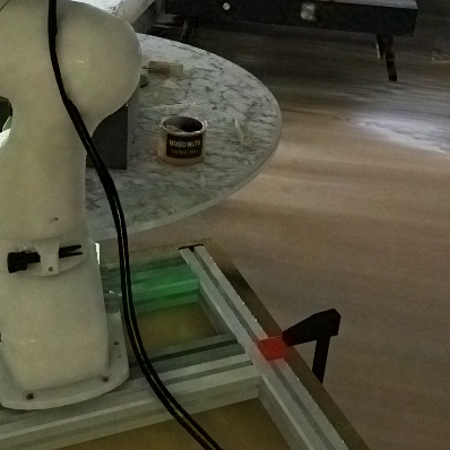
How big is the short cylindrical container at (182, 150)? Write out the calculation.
Physical size ~ 8.1 cm
Edge pixels: (158, 138), (205, 140)
Size in pixels = sqrt((205 - 158)**2 + (140 - 138)**2) = 47 px
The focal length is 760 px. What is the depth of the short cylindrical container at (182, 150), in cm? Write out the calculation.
Distance = focal length * physical size / size in pixels = 760 * 8.1 / 47 = 131.0 cm
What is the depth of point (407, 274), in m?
2.336
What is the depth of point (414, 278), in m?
2.316
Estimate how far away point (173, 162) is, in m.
1.298
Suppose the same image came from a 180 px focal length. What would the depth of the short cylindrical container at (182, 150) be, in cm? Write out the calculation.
Distance = focal length * physical size / size in pixels = 180 * 8.1 / 47 = 31.0 cm
